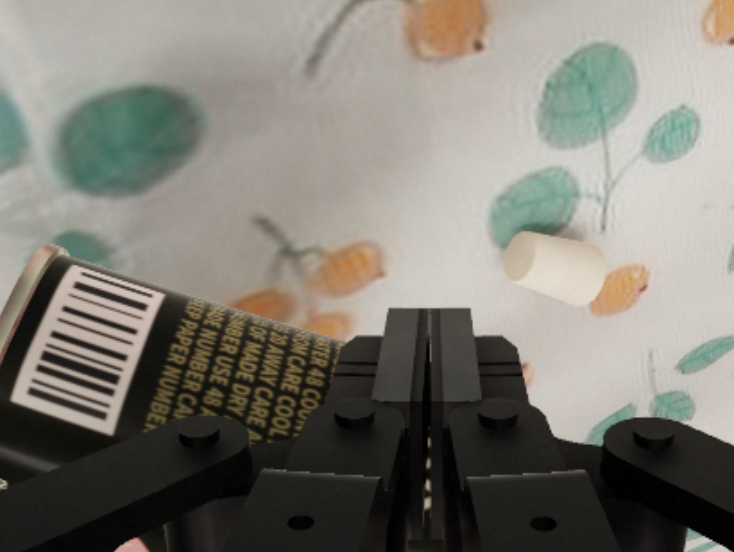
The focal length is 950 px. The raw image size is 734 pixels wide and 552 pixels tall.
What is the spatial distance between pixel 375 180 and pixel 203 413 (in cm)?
10.9

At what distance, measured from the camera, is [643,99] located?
0.865 feet

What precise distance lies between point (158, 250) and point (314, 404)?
9.5 cm

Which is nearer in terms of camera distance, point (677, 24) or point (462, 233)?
point (677, 24)

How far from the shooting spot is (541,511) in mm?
86

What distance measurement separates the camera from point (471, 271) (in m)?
0.289

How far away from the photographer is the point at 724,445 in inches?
4.11

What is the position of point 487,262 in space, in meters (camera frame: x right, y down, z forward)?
(0.037, -0.004, 0.289)

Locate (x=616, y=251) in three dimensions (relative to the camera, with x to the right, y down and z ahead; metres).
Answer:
(0.083, -0.007, 0.308)

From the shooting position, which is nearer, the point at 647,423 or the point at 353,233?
the point at 647,423

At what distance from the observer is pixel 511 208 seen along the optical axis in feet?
0.906

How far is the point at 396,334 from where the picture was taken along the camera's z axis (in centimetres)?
14.3

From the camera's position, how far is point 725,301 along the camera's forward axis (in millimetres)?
355

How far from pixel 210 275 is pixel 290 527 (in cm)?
17.3

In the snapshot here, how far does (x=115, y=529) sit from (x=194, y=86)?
13.7 cm

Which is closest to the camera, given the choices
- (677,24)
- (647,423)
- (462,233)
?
(647,423)

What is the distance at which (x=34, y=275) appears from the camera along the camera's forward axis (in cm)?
16.3
